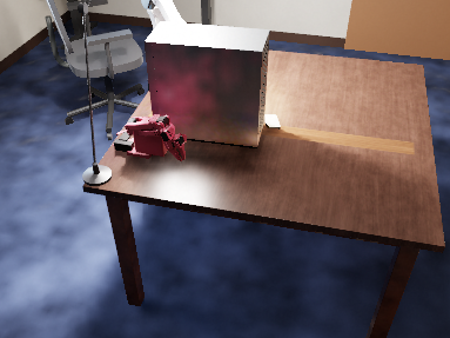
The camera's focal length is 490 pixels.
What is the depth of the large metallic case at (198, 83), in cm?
178.1
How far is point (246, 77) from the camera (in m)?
1.694
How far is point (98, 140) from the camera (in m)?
3.230
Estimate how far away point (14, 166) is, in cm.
304.4
